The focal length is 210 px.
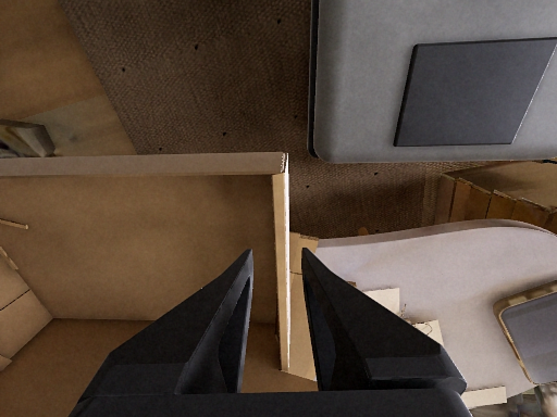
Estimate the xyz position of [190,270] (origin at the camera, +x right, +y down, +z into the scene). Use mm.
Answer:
(-90, 64, 216)

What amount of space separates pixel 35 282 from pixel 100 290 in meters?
0.07

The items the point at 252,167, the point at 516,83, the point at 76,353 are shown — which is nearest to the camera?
the point at 252,167

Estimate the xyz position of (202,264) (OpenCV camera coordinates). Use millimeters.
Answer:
(-76, 56, 211)

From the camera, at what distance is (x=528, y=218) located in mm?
373

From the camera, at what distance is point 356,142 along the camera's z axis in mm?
381

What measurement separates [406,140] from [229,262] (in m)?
0.36

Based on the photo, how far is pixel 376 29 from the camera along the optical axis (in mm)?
309

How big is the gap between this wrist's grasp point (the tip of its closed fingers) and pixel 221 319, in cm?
6.0

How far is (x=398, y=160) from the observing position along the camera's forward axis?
15.98 inches

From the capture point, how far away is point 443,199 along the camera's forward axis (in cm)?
60.5

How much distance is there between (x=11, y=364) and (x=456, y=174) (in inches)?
34.36

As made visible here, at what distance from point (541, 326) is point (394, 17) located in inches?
16.66

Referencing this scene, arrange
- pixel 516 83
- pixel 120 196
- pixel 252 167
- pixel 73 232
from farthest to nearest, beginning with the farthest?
pixel 516 83
pixel 73 232
pixel 120 196
pixel 252 167

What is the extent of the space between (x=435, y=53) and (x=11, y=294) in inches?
24.32

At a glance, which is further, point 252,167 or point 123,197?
point 123,197

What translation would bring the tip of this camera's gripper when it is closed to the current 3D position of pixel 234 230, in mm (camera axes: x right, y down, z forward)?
(-39, -7, 72)

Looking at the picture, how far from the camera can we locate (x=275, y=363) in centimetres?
20.9

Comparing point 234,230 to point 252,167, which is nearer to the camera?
point 252,167

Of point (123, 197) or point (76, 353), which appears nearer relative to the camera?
point (123, 197)

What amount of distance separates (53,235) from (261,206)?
206 mm

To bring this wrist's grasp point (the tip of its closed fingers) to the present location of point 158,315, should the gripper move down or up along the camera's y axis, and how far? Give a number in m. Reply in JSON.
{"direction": "down", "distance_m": 0.101}

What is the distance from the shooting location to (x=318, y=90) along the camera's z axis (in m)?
0.37

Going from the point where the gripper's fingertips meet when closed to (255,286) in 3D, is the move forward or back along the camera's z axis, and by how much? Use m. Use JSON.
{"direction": "forward", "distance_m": 0.103}

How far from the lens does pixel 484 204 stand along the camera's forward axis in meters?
0.47

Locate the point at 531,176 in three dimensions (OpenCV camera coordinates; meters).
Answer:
(0.563, -0.071, 0.466)

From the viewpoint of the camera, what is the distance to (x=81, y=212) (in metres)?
0.19
